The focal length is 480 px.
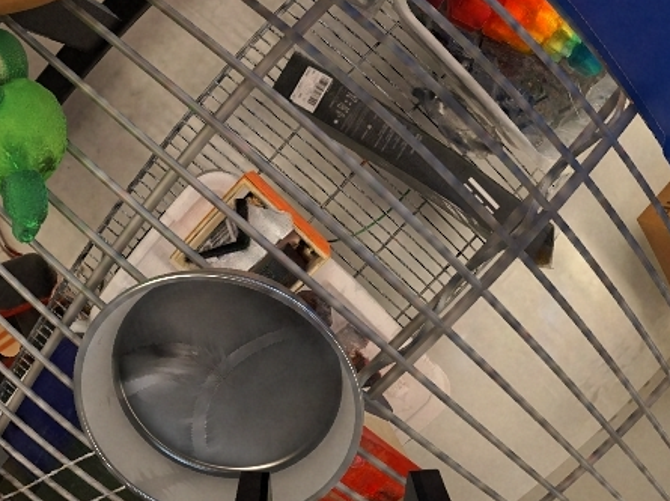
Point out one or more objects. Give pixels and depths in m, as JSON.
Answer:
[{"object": "silver pot", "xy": [253, 357], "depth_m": 0.169}, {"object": "green plush toy", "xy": [26, 131], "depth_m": 0.125}]

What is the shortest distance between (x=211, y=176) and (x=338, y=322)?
9.68 inches

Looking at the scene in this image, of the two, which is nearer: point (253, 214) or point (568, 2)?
point (568, 2)

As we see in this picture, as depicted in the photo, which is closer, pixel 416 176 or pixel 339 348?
pixel 339 348

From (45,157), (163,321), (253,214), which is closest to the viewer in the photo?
(45,157)

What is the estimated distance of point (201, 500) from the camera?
16.1 centimetres

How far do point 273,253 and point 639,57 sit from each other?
14.4cm

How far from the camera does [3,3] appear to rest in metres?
0.114

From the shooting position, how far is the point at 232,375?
170 millimetres

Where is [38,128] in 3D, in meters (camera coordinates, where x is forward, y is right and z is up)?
(0.127, -0.092, 0.040)

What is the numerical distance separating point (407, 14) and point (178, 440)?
0.570 m

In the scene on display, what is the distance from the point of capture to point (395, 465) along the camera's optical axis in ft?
1.455

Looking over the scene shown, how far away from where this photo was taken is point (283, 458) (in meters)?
0.179

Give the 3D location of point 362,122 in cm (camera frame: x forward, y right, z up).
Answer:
(61.3, 3.6, 16.8)

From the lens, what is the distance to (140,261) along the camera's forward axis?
22.66 inches

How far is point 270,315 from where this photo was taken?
166mm

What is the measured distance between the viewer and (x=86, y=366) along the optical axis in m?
0.142

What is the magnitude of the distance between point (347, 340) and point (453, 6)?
17.35 inches
